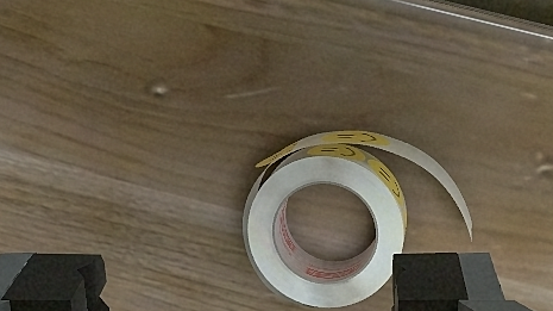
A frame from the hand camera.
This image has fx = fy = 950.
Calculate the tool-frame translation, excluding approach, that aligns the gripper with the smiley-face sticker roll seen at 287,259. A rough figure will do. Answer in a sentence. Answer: To center the smiley-face sticker roll seen at 287,259 on the tool axis, the gripper moves 1 cm left and 11 cm down.
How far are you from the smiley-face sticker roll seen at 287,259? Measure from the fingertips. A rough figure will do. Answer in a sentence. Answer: The smiley-face sticker roll seen at 287,259 sits 26 cm from the gripper's fingertips.
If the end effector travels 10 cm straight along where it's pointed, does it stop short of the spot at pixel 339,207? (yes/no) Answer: yes
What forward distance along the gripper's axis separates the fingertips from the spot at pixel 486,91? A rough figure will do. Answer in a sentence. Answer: The forward distance from the fingertips along the gripper's pointing direction to the spot at pixel 486,91 is 25 cm.
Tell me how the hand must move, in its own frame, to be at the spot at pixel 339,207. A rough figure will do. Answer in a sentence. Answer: The TCP reaches the spot at pixel 339,207 after a tool-frame translation of 1 cm right, 10 cm down and 25 cm forward.
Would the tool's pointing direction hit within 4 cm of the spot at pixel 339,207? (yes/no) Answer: no
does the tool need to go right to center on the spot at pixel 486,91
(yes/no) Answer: yes
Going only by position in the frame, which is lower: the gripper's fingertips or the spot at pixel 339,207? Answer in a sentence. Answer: The gripper's fingertips are lower in the frame.
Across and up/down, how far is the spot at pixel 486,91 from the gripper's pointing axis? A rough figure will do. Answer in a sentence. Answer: The sideways and vertical offset from the gripper's axis to the spot at pixel 486,91 is 7 cm right and 4 cm down.
